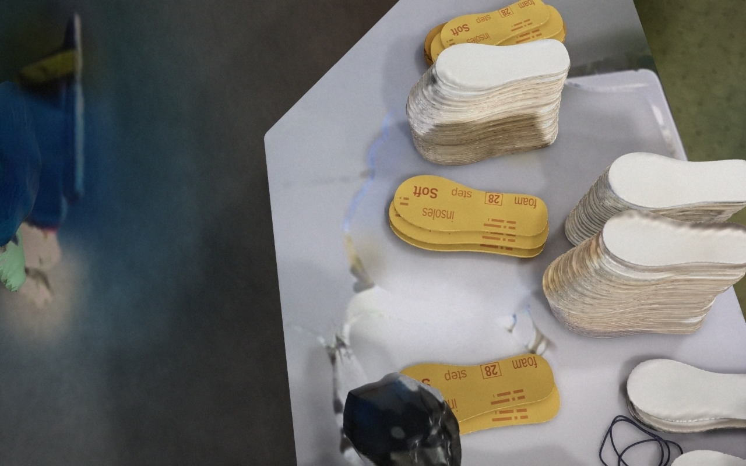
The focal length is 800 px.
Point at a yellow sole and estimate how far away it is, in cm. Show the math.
Position in the image: (430, 195)
Opposite edges: (394, 195), (545, 226)
Apparent span = sqrt((545 - 394)^2 + (226 - 195)^2) = 154 px
Real span: about 19.8 cm
Depth = focal length * real span / apparent span = 800 * 19.8 / 154 = 102.9 cm
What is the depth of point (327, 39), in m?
2.17
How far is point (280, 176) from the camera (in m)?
1.10
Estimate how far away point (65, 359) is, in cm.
178.6
